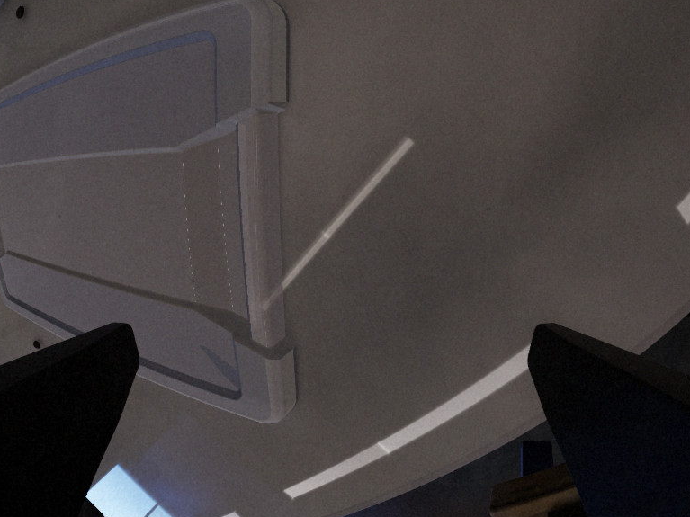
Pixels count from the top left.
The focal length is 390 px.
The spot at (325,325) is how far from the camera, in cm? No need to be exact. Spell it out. Fourteen centimetres
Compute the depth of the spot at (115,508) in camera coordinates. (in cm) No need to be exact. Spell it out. Thirty-three centimetres
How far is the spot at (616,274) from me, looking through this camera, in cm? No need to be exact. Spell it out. Ten centimetres
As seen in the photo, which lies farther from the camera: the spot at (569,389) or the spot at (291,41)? The spot at (291,41)
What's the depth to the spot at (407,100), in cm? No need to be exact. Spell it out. Eleven centimetres
